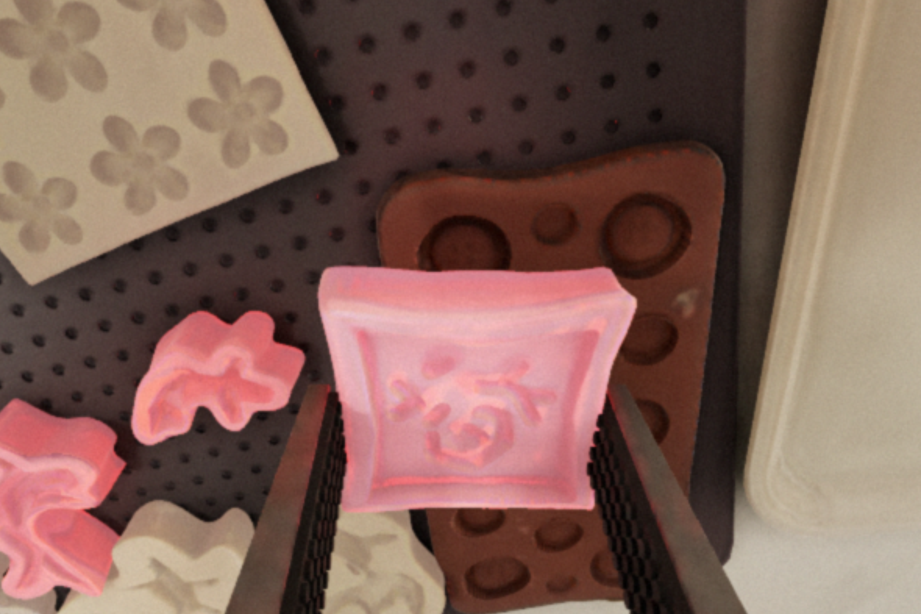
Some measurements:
Along the tool axis, the large pink fish mould near x=52, y=485 sits beyond the tool tip by 51 millimetres.
Looking down the gripper's axis, the fingertips are behind the small pink fish mould near x=216, y=352 by 50 millimetres.
Measured against the claw, the large pink fish mould near x=52, y=485 lies left.
The small pink fish mould near x=216, y=352 lies to the gripper's left.
